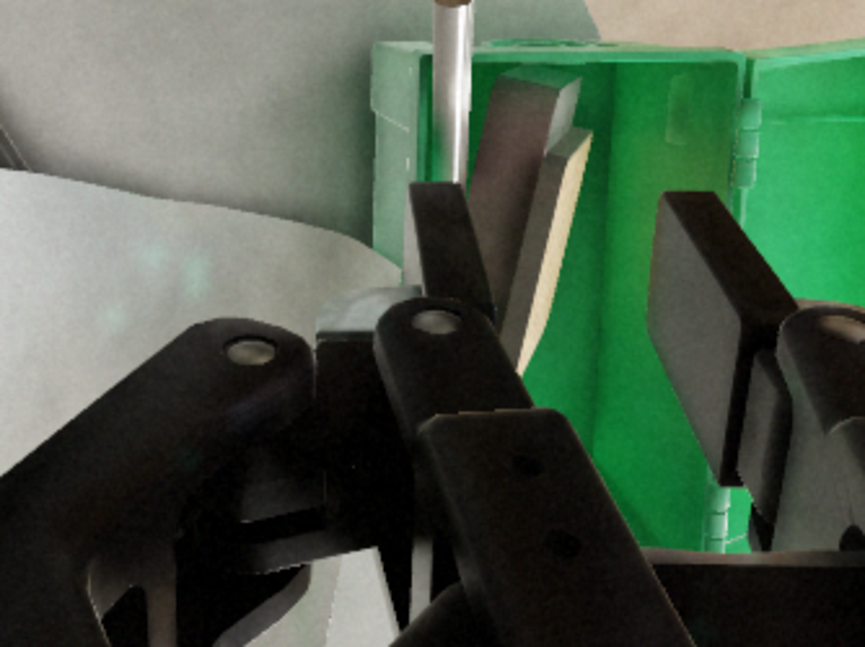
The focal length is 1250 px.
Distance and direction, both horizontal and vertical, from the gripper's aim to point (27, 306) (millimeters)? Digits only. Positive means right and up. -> (-107, -76)
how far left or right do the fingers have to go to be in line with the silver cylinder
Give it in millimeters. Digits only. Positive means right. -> -5
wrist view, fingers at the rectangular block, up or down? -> down
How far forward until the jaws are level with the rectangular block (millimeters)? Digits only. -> 101
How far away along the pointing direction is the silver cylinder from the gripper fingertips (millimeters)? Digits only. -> 101
